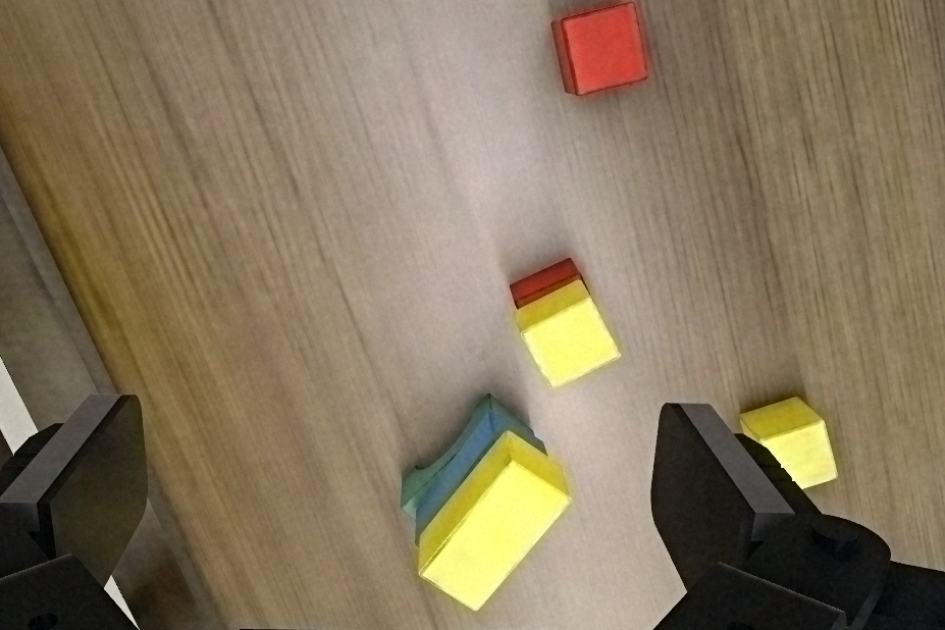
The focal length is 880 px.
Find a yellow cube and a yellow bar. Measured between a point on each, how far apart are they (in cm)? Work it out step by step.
Yellow cube: at (552, 333), depth ≈ 34.4 cm
Yellow bar: at (494, 501), depth ≈ 33.3 cm
Gap in the image plane ≈ 6.7 cm
Depth gap = 34.4 - 33.3 = 1.1 cm
Total distance = sqrt(gap in the image plane^2 + depth gap^2) = sqrt(6.7^2 + 1.1^2) = 6.8 cm
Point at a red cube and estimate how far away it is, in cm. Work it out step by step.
Pixel: (606, 34)
Edges: (592, 11), (609, 88)
Size in the image = sqrt((609 - 592)^2 + (88 - 11)^2) = 79 px
True size ≈ 3.0 cm
Distance from the camera = focal length * true size / size in the image = 880 * 3.0 / 79 = 33.4 cm
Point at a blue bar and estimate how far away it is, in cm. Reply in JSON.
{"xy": [487, 439], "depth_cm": 36.3}
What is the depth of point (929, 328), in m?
0.402
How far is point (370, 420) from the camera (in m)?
0.419
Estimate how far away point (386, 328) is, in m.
0.406
